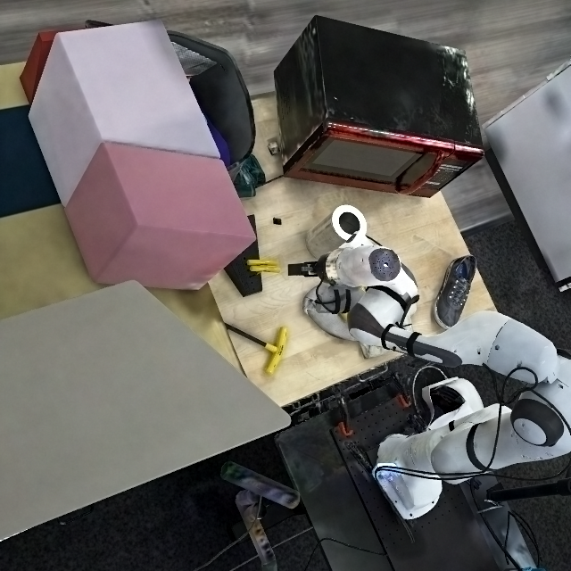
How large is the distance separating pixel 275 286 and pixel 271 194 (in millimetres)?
264

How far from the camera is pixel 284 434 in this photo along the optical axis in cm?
211.2

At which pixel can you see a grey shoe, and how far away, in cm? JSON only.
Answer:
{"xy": [457, 282], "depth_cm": 227.4}

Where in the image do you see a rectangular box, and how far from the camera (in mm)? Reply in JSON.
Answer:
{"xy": [119, 90], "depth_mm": 1369}

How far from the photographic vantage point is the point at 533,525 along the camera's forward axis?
128.41 inches

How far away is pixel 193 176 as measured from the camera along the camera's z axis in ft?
4.52

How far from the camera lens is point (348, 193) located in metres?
2.30

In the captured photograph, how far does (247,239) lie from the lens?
4.567 feet

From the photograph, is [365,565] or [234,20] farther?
[234,20]

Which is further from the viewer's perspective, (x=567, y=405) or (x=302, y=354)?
(x=302, y=354)

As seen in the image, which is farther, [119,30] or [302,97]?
[302,97]

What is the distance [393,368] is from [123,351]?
6.916ft

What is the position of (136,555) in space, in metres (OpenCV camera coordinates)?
(-0.475, 0.862, 2.591)

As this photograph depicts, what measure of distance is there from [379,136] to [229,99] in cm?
38.7

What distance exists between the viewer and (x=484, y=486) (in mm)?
2320

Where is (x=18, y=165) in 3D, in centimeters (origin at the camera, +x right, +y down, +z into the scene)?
(-50.8, -22.8, 154.3)

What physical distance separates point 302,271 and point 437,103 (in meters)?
0.66

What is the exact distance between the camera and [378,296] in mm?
1701

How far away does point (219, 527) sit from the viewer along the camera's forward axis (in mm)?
2728

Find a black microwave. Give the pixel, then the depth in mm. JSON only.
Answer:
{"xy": [412, 128], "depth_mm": 2085}
